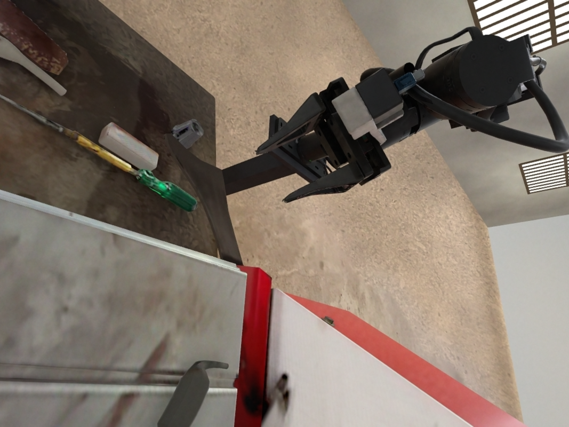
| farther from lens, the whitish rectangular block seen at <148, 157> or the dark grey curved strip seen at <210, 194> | The whitish rectangular block |
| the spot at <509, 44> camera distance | 30.2 cm |
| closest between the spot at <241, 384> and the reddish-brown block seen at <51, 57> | The spot at <241, 384> |
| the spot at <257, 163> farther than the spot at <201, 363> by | 60.3 cm |
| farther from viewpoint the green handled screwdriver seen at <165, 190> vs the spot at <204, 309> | The green handled screwdriver seen at <165, 190> |
